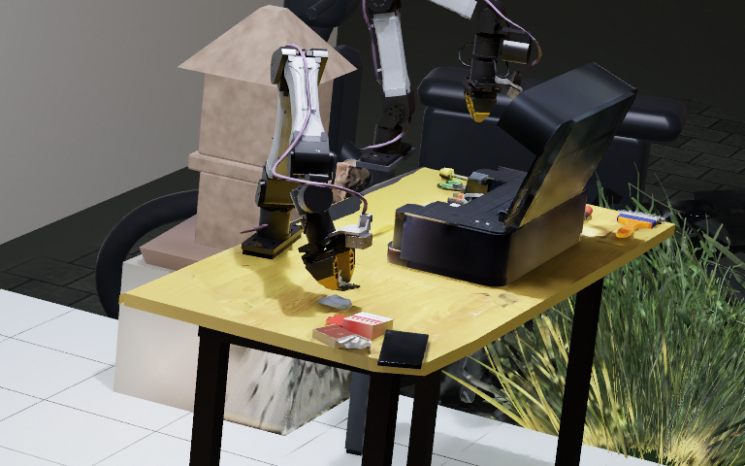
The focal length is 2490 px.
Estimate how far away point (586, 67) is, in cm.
513.0
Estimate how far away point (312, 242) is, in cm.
467.8
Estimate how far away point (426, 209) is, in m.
4.992
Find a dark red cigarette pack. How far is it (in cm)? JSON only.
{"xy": [330, 336], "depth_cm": 448.3}
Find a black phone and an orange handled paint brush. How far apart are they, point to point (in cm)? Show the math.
Black phone: pixel (401, 351), depth ≈ 447.0 cm
Orange handled paint brush: pixel (639, 218), depth ≈ 545.4 cm
Offset in the image plane ≈ 58.8 cm
Depth offset = 545.4 − 447.0 = 98.4 cm
Total distance = √(offset in the image plane² + depth offset²) = √(58.8² + 98.4²) = 114.6 cm
